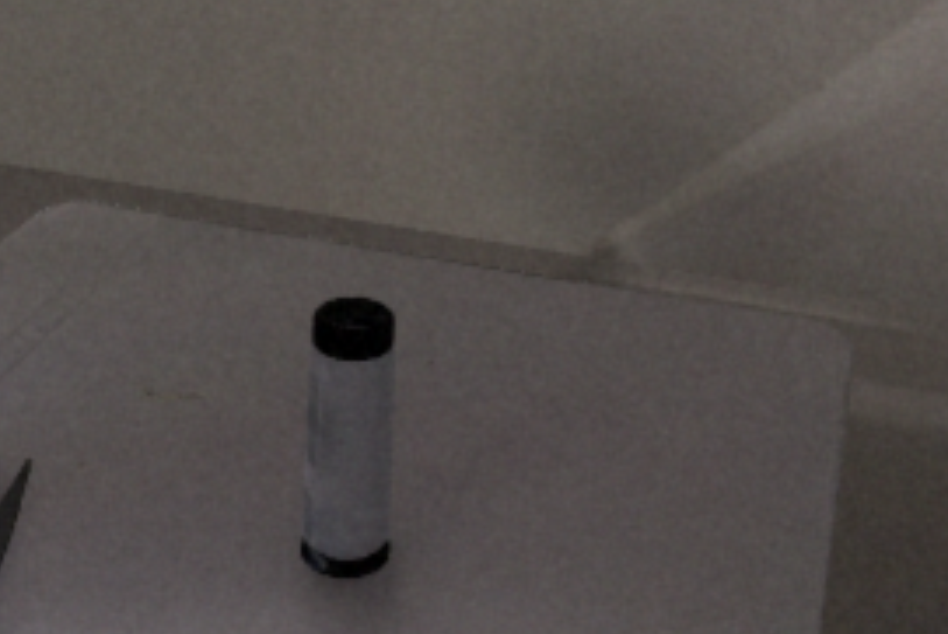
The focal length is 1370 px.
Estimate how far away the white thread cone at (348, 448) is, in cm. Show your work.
Physical span ≈ 13.4 cm
Edge pixels: (345, 577), (352, 298)
Apparent span = √((352 - 345)² + (577 - 298)²) = 279 px
Distance = focal length · physical span / apparent span = 1370 · 13.4 / 279 = 65.8 cm
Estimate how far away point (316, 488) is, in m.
0.623
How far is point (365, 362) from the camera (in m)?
0.584
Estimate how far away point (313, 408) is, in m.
0.605
